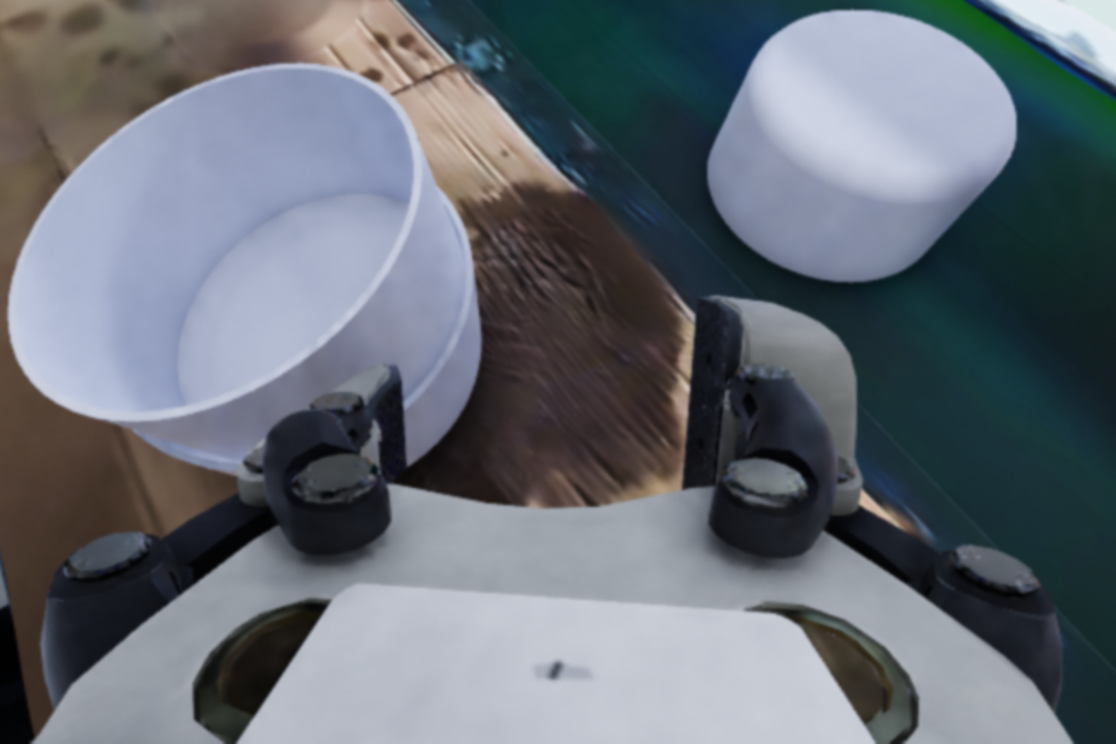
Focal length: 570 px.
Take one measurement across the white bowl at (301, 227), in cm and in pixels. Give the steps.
Physical size: about 15.7 cm
Edge pixels: (13, 350), (438, 190)
Size in pixels = sqrt((438 - 13)^2 + (350 - 190)^2) = 454 px
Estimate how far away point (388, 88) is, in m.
0.424
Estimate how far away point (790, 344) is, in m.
0.093
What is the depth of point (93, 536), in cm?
29.8
